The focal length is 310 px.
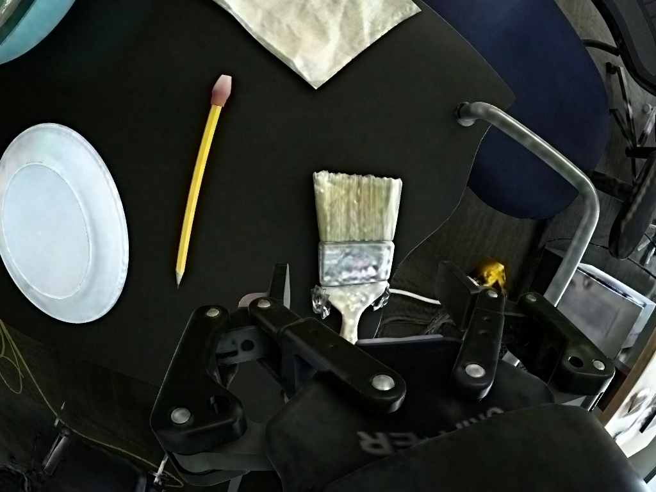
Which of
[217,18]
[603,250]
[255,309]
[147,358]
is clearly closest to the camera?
[255,309]

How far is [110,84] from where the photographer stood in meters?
0.173

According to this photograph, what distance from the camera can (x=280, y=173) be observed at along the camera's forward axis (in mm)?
211

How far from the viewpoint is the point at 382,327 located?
1.067 metres

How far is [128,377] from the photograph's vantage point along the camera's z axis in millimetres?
1075

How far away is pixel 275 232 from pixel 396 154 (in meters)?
0.104

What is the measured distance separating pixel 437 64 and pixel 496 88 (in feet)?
0.180

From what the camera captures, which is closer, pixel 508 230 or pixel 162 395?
pixel 162 395

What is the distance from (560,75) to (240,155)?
0.602 metres

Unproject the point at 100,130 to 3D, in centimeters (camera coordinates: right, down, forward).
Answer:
(-17.6, -8.9, 18.3)

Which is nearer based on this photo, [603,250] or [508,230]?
[508,230]

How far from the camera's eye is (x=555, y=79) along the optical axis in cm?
41.3

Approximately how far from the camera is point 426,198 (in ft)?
0.743

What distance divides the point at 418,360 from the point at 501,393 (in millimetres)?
27

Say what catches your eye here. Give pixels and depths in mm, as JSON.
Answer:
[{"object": "paint brush", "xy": [356, 266], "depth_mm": 222}, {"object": "white plate", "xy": [79, 229], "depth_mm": 195}, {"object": "yellow pencil", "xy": [220, 96], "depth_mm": 178}, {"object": "black chair", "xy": [643, 154], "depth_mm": 759}]

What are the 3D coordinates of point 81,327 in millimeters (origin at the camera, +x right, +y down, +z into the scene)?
(-247, 81, 235)

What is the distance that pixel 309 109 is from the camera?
0.198 meters

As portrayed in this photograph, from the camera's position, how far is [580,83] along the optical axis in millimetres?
419
